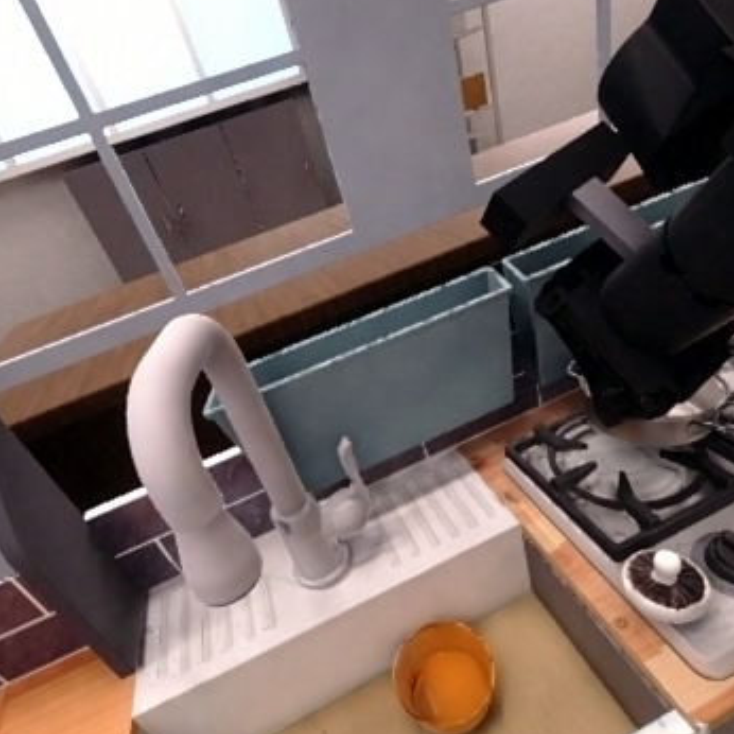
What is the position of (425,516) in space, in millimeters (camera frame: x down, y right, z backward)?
(133, 51, -413)

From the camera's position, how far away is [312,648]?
1.186 feet

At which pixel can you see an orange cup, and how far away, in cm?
[429, 662], 39.4 cm

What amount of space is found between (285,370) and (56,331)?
0.52 metres

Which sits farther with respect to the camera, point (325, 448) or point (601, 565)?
point (325, 448)

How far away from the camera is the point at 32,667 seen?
15.08 inches

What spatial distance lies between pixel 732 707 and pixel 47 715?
45.4 centimetres

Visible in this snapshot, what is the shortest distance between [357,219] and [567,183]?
15.2 cm

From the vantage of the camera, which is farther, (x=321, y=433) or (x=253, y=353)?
(x=253, y=353)

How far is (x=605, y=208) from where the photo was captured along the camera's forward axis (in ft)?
0.85

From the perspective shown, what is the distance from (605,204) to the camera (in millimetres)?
260

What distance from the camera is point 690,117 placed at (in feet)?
0.64

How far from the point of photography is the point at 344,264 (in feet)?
1.98

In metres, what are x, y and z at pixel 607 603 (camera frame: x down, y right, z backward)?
(0.157, 0.159, -0.308)

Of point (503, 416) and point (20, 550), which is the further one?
point (503, 416)

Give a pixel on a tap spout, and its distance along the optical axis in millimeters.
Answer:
[221, 565], 214 millimeters

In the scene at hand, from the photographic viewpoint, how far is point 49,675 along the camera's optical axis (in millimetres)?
379

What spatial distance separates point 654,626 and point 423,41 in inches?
15.77

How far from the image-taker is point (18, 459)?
338mm
